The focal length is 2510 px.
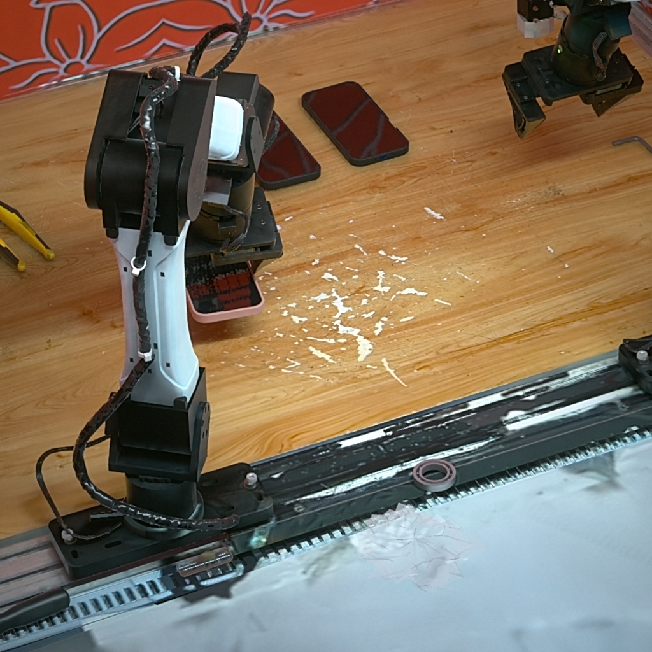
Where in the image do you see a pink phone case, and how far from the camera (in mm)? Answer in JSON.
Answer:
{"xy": [232, 314], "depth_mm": 2517}

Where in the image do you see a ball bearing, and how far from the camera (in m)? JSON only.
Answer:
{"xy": [449, 479], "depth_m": 2.375}

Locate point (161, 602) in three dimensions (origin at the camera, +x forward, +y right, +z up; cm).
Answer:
(231.8, -15.2, -25.5)

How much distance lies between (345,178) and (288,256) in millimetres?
157

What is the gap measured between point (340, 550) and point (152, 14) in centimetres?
90.8

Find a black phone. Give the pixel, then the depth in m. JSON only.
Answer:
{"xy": [369, 134], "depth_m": 2.838}

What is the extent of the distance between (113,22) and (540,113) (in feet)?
1.966

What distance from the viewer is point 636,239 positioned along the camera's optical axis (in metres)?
2.693

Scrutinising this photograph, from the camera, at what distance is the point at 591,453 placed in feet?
7.975

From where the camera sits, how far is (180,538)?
230.9 centimetres

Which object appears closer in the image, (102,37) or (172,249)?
(172,249)

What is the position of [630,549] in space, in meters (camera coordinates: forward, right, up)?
(2.311, 0.280, -0.206)

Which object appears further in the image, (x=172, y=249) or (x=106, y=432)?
(x=106, y=432)

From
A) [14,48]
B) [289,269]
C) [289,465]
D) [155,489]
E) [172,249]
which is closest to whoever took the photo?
[172,249]

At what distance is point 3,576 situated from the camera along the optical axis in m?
2.300

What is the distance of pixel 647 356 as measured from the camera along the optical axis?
2494 millimetres

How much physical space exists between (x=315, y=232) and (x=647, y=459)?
1.630 feet

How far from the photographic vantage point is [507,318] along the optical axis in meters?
2.587

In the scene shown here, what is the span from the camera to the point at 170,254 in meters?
2.131

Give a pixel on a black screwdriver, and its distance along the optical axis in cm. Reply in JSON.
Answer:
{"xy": [60, 602], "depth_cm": 224.8}

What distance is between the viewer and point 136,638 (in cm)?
222.8

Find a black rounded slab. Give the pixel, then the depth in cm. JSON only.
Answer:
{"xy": [328, 134], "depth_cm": 284.2}
